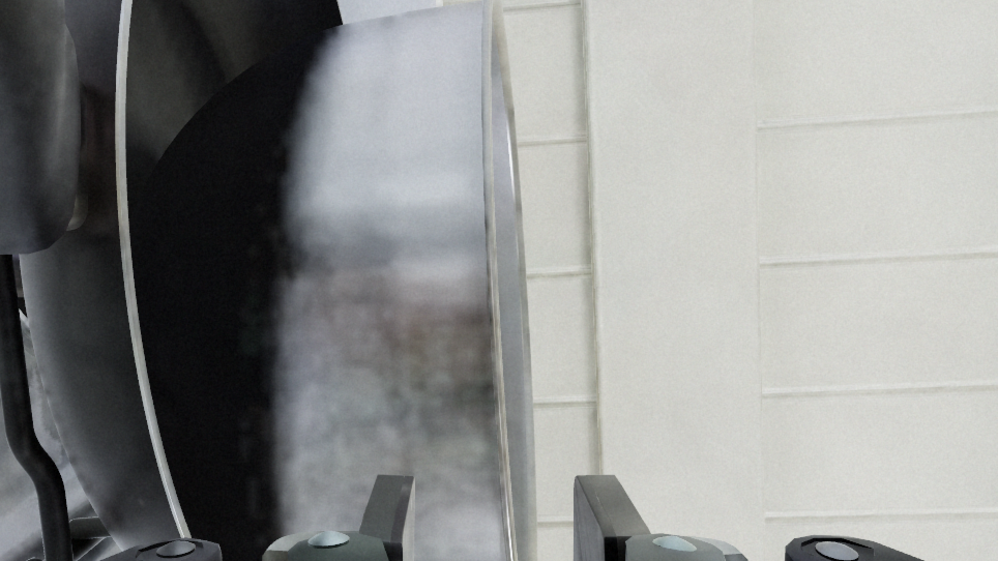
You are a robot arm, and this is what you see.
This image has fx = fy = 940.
[request] I need to line up with the stove grate near (61, 538). How far sideways (cm)? Answer in JSON. Positive means left.
[reply] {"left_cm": 11}
[request] what's the forward distance to the surface at (142, 8) from the fingertips along the tool axis
Report lengths in cm. Answer in JSON.
[reply] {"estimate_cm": 15}
[request] How far away along the pointing direction is the stove grate near (61, 538) from the gripper fingertips (cm)? Answer in JSON.
[reply] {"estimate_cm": 8}
[request] In the left-right direction, how far is the surface at (293, 441) from the fingers (cm)? Answer in JSON. Positive means left.
[reply] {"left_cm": 5}
[request] Distance, please: fingertips to the surface at (10, 357). Report lengths in cm. Answer in JSON.
[reply] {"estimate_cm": 14}
[request] how far is the stove grate near (61, 538) off the gripper line vertically in the hand cam
Report lengths in cm. Answer in JSON. Count down as positive.
[reply] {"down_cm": 3}
[request] left/right distance from the fingertips to the surface at (142, 8)
Report lengths in cm. Answer in JSON. Use signs: + is left.
[reply] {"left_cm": 11}
